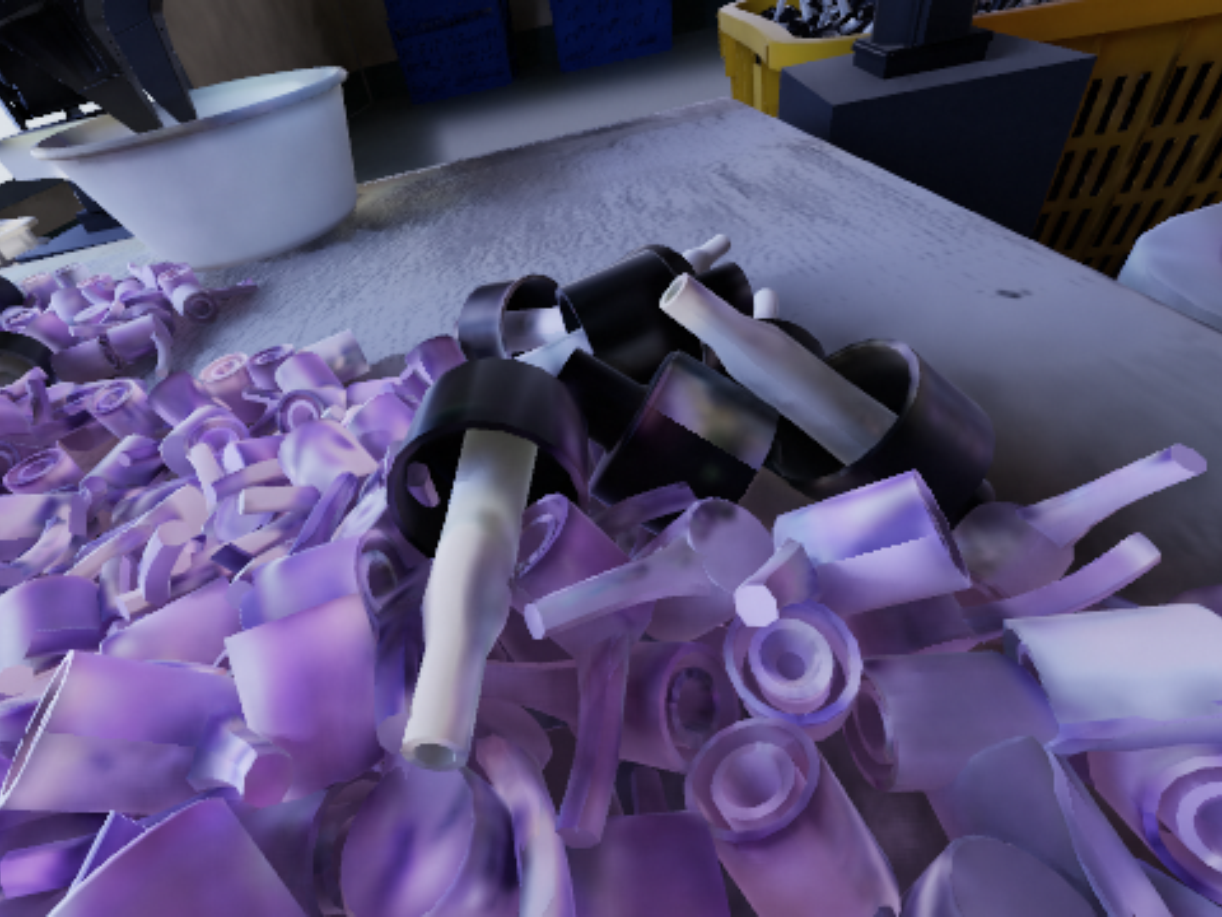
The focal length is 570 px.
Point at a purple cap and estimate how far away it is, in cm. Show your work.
Position in the image: (734, 783)
Edges: (731, 874), (849, 797)
Apparent size = √((849 − 731)² + (874 − 797)²) = 141 px
True size ≈ 1.5 cm
Depth = focal length × true size / apparent size = 570 × 1.5 / 141 = 6.1 cm
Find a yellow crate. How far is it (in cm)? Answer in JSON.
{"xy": [1103, 34], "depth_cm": 50.8}
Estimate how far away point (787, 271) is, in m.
0.204
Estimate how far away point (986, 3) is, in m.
0.602
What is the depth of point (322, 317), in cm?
25.3
